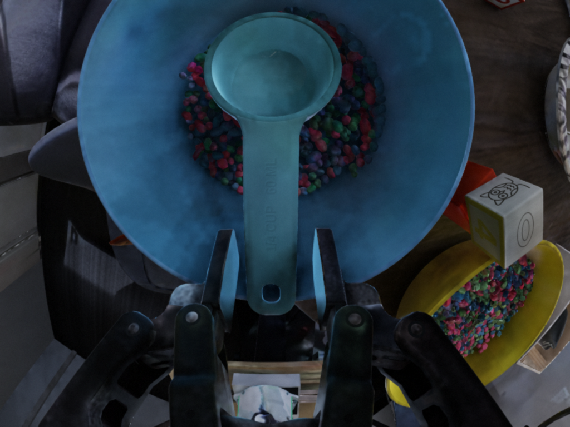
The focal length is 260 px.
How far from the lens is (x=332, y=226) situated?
141 millimetres

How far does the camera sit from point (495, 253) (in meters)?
0.094

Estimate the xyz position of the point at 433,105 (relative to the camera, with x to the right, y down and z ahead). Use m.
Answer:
(0.072, -0.052, 0.106)

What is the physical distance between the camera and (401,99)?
123mm

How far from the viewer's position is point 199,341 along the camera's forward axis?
0.211ft

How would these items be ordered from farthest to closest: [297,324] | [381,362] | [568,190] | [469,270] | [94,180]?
1. [297,324]
2. [568,190]
3. [469,270]
4. [94,180]
5. [381,362]

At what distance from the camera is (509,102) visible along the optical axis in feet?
0.466

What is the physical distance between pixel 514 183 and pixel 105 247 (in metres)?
1.765

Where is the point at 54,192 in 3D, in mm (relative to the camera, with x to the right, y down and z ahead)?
(-1481, -138, 1230)

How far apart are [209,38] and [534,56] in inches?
10.31

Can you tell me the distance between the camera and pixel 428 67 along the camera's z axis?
99 millimetres

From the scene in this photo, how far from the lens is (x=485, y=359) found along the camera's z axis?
7.14 inches

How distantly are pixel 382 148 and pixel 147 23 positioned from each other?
14.0cm

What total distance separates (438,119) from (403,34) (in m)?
0.046

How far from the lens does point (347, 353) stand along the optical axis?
62 mm

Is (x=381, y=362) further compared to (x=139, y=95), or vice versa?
(x=139, y=95)

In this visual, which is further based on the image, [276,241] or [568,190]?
[568,190]
